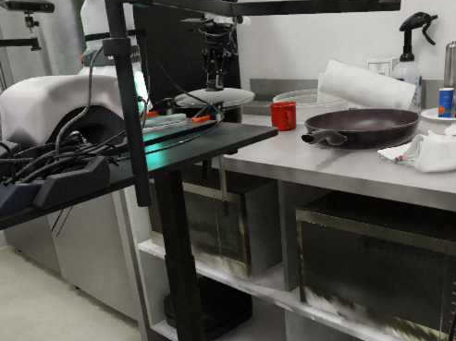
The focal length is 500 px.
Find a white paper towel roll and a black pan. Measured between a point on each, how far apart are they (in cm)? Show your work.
White paper towel roll: pixel (375, 95), depth: about 156.5 cm
Black pan: pixel (376, 122), depth: about 150.4 cm
Gap in the image plane: about 9.8 cm
Depth gap = 156.5 - 150.4 = 6.1 cm
Distance = sqrt(gap in the image plane^2 + depth gap^2) = sqrt(9.8^2 + 6.1^2) = 11.5 cm
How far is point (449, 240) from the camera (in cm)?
104.3
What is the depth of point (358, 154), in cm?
126.0
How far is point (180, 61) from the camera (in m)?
2.067
